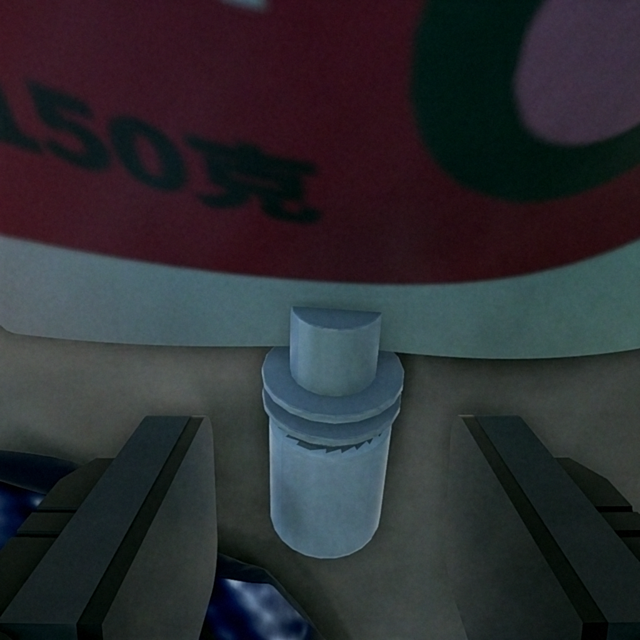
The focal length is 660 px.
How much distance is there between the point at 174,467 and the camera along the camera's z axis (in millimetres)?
61

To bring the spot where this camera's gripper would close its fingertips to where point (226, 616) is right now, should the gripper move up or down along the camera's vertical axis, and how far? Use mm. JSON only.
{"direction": "down", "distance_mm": 20}

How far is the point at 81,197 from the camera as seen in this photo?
0.203 feet

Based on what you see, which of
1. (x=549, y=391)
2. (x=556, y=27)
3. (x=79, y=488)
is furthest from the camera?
(x=549, y=391)

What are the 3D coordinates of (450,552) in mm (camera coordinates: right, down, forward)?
(16, 28, 79)

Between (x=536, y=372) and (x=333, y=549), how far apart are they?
1.34 inches

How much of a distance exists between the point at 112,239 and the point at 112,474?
2.2cm

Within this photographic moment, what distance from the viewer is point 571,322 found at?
70 mm

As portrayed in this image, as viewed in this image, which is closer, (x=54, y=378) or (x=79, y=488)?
(x=79, y=488)

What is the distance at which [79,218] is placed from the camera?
6.4 centimetres

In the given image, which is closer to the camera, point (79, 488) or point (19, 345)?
point (79, 488)

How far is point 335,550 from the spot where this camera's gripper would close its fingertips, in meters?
0.011

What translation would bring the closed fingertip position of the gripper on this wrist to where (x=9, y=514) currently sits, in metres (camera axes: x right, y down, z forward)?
(-0.040, 0.002, 0.009)

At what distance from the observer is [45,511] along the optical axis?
62 mm

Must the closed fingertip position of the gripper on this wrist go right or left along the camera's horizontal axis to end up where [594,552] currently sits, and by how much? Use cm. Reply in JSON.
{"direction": "right", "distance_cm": 1.9}

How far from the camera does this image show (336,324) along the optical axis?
67mm

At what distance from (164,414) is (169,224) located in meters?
0.039

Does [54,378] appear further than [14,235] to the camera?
Yes

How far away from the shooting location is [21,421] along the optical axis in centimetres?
9.5

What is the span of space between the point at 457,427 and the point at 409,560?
0.043 meters

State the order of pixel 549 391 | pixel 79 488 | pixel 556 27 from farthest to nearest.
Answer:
pixel 549 391
pixel 79 488
pixel 556 27

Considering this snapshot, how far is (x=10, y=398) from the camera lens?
0.092m

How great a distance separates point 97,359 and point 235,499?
0.031m

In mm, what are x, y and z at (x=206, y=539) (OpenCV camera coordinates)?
(-13, 25, 75)

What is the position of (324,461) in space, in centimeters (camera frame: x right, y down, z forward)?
(0.1, 1.6, 7.3)

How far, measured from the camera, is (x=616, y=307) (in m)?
0.069
